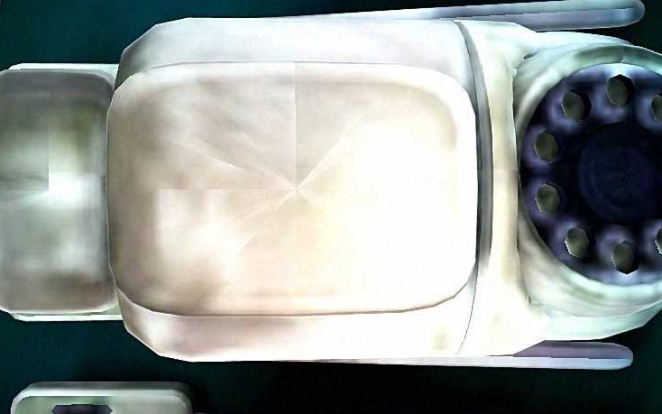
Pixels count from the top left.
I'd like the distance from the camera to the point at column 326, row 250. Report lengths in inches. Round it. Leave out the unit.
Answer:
7
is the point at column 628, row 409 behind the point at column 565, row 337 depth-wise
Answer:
yes
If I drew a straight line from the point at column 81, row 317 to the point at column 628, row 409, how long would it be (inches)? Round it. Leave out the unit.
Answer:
7
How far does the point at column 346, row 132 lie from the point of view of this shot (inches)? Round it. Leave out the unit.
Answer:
7
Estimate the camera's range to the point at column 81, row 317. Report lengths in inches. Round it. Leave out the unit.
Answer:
12
